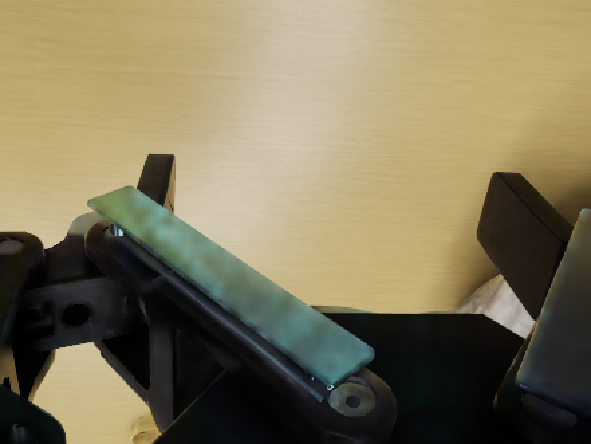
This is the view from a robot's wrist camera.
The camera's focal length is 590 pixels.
what is distance of the surface at x=536, y=310 to the camera
In mm, please.
Answer: The estimated depth of the surface at x=536, y=310 from the camera is 139 mm.
what is distance of the surface at x=387, y=364 to the camera
In mm, please.
Answer: The estimated depth of the surface at x=387, y=364 from the camera is 91 mm.
what is distance of the surface at x=355, y=432 to the camera
In mm, please.
Answer: The estimated depth of the surface at x=355, y=432 from the camera is 72 mm.
what is distance of the surface at x=412, y=276 to the camera
In mm, please.
Answer: The estimated depth of the surface at x=412, y=276 from the camera is 471 mm.
what is distance of the surface at x=261, y=116 to the camera
In mm, please.
Answer: The estimated depth of the surface at x=261, y=116 from the camera is 382 mm.
what is distance of the surface at x=319, y=377 to the camera
In mm, please.
Answer: The estimated depth of the surface at x=319, y=377 from the camera is 73 mm.
How much distance separates the camera from the surface at x=367, y=12? In mm, please.
Answer: From where the picture was taken, the surface at x=367, y=12 is about 356 mm away.
Checking: how far is the surface at x=355, y=432 from the surface at x=536, y=310? In mm, please.
Answer: In the real scene, the surface at x=355, y=432 and the surface at x=536, y=310 are separated by 83 mm, point to point.
